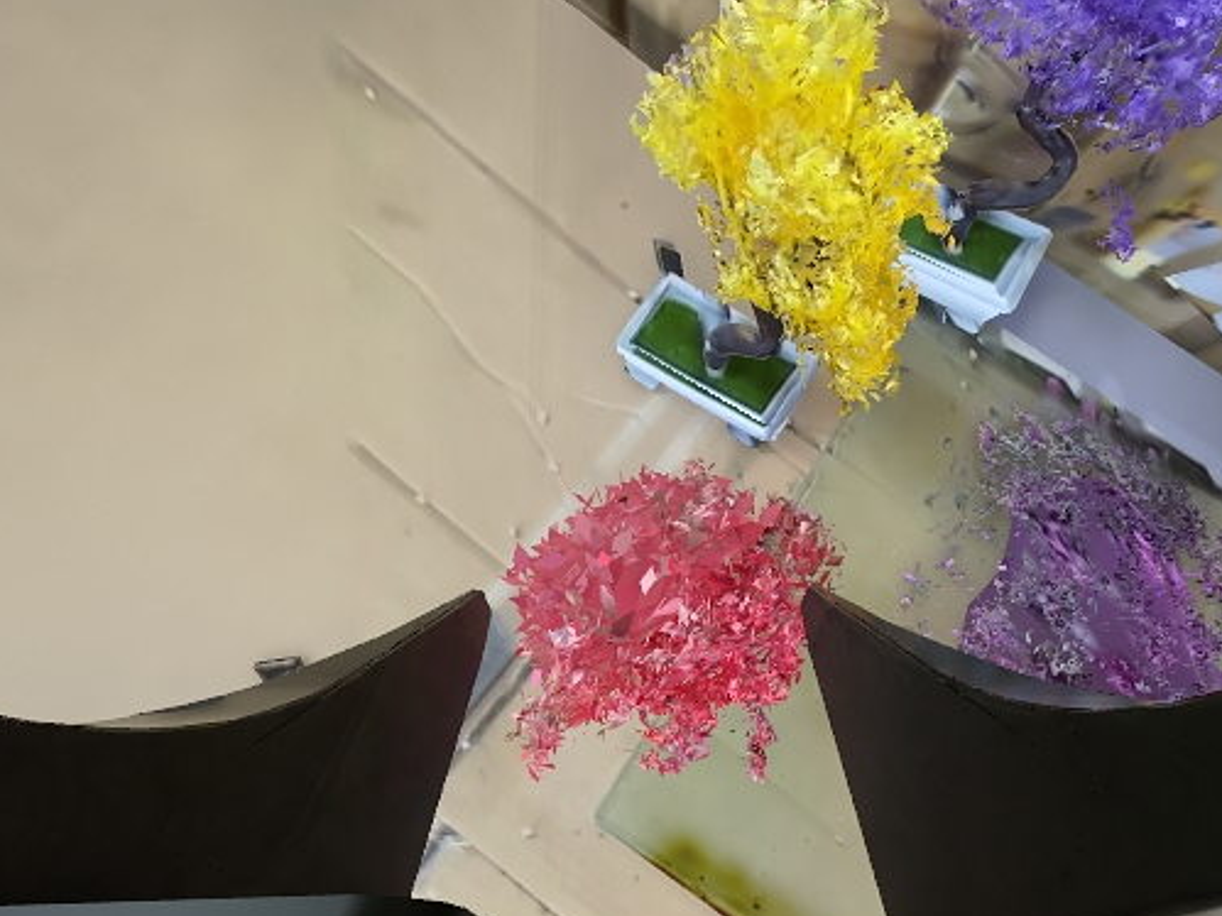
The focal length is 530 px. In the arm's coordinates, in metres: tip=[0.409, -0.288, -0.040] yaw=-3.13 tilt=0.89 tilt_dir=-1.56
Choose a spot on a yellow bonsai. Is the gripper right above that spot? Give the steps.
Yellow bonsai: pixel (757, 104)
Going straight down, the gripper lands at: (647, 578)
Offset right in the image ≈ 0.032 m
Offset up in the image ≈ 0.131 m
Image right, in the arm's axes = (cos(yaw), sin(yaw)) = (cos(-3.13), sin(-3.13)) = (-1.000, -0.012)
Image up, in the arm's axes = (-sin(yaw), cos(yaw)) = (0.012, -1.000)
Move = offset right * image right + offset up * image up = 0.032 * (-1.000, -0.012) + 0.131 * (0.012, -1.000) = (-0.030, -0.131) m
Target = tip + move = (0.409, -0.288) + (-0.030, -0.131) = (0.379, -0.419) m
Length of the move = sqrt((-0.030)^2 + (-0.131)^2) = 0.134 m
Lined up (within 0.02 m)? 0.134 >= 0.02, so no
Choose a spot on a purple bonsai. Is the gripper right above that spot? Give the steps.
Purple bonsai: pixel (983, 238)
Going straight down, the gripper lands at: (647, 578)
Offset right in the image ≈ 0.203 m
Offset up in the image ≈ 0.196 m
Image right, in the arm's axes = (cos(yaw), sin(yaw)) = (cos(-3.13), sin(-3.13)) = (-1.000, -0.012)
Image up, in the arm's axes = (-sin(yaw), cos(yaw)) = (0.012, -1.000)
Move = offset right * image right + offset up * image up = 0.203 * (-1.000, -0.012) + 0.196 * (0.012, -1.000) = (-0.201, -0.198) m
Target = tip + move = (0.409, -0.288) + (-0.201, -0.198) = (0.208, -0.486) m
Length of the move = sqrt((-0.201)^2 + (-0.198)^2) = 0.282 m
Lined up (within 0.02 m)? 0.282 >= 0.02, so no
